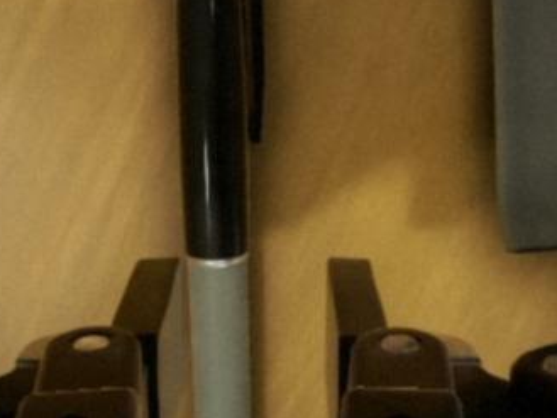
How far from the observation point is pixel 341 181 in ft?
0.713

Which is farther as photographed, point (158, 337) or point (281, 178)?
point (281, 178)

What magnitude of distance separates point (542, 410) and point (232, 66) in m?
0.098

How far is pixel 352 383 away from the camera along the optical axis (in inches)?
4.79

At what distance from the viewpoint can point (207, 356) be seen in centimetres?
21.5

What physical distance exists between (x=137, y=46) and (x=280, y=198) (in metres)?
0.041

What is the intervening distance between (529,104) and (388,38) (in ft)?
0.097

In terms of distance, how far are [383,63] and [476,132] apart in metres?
0.023

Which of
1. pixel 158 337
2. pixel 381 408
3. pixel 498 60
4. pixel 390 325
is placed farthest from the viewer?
pixel 390 325

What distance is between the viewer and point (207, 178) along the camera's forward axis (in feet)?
0.667

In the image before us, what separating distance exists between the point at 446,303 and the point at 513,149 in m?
0.036

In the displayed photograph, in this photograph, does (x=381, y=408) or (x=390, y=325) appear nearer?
(x=381, y=408)

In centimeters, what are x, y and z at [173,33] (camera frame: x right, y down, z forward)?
(-2.0, -3.4, 20.8)

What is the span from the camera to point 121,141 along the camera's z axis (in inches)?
8.43

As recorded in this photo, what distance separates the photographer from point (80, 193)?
217 mm

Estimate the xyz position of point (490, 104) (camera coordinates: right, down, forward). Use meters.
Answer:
(0.042, -0.021, 0.214)

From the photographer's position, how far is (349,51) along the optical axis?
0.690 feet

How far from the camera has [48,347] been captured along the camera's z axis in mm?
131

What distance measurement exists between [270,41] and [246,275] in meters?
0.046

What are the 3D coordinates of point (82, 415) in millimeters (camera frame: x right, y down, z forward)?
(-19, 20, 104)

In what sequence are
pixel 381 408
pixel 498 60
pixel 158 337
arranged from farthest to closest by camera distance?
pixel 498 60
pixel 158 337
pixel 381 408

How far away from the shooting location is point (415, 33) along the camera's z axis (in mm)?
209

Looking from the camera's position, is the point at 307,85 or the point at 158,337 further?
the point at 307,85
